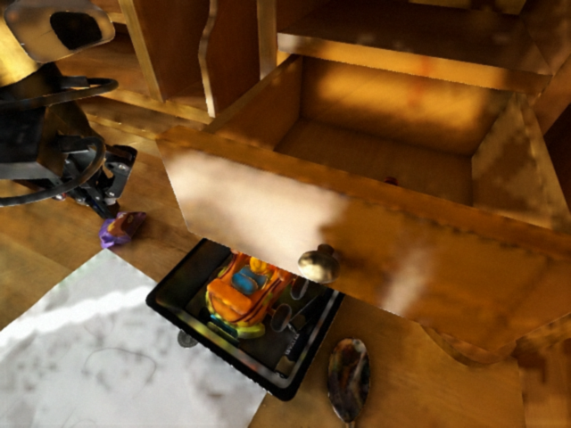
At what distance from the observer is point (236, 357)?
0.245m

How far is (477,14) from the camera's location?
0.934 feet

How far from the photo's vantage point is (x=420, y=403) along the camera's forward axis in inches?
10.56

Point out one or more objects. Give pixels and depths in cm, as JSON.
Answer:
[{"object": "orange toy car", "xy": [254, 281], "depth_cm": 28.2}, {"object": "metal spoon", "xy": [353, 364], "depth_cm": 28.5}]

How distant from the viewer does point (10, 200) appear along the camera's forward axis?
136 millimetres

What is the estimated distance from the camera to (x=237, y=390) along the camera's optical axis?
269mm

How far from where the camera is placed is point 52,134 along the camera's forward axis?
0.163 meters

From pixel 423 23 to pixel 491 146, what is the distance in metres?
0.131

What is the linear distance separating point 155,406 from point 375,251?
26.1cm

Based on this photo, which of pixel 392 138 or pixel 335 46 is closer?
pixel 335 46

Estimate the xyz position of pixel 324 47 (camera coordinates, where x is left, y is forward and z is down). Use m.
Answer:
(-0.031, 0.219, -0.131)

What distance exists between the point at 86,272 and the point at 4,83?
0.784 ft

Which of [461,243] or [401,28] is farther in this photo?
[401,28]

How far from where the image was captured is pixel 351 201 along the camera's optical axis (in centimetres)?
11.7

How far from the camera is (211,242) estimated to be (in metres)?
0.331

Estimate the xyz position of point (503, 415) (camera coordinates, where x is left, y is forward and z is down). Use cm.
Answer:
(-20.7, 26.4, 19.1)

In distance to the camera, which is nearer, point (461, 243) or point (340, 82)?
point (461, 243)

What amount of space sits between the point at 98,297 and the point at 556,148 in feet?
1.909
